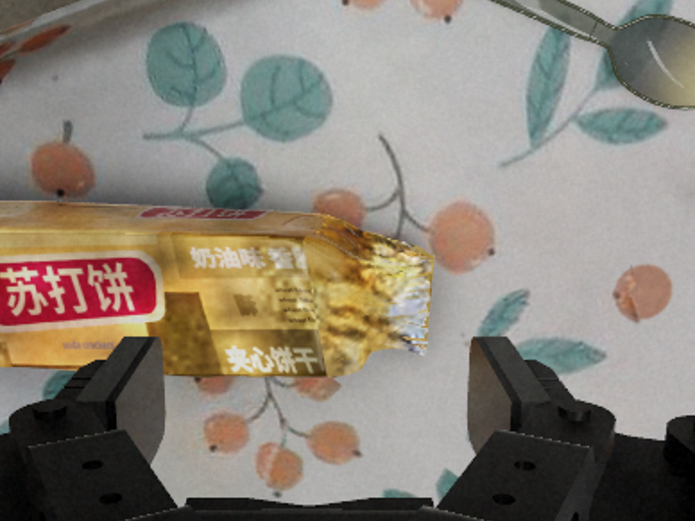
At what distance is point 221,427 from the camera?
1.195 feet

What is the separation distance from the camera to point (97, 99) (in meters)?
0.329

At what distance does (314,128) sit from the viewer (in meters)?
0.335

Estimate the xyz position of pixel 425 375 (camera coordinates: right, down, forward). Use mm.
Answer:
(33, 49, 362)

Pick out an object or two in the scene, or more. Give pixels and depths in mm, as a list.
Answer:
- gold biscuit package (115, 273): 304 mm
- grey spoon (656, 56): 332 mm

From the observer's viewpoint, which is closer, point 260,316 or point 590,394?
point 260,316

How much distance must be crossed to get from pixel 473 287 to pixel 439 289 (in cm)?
1.4

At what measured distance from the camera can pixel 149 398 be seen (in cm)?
15.9

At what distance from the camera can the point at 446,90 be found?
0.333m

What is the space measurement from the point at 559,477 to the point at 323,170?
251mm

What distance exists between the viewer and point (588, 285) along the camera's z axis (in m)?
0.354

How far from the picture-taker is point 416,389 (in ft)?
1.191

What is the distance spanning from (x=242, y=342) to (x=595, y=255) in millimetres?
149

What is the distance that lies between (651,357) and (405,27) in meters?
0.172

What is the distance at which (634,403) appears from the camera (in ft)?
1.208

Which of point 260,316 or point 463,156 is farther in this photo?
point 463,156

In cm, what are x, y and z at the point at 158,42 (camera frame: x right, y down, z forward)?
(-7.2, -8.3, 32.5)

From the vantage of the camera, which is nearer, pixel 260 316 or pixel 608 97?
pixel 260 316
